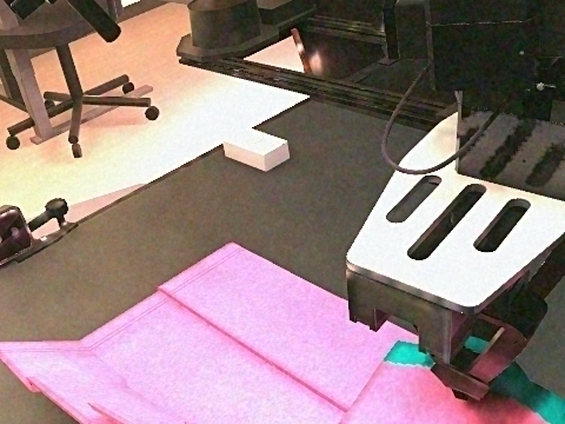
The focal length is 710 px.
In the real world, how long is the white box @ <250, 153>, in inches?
Roughly 2.9 inches.
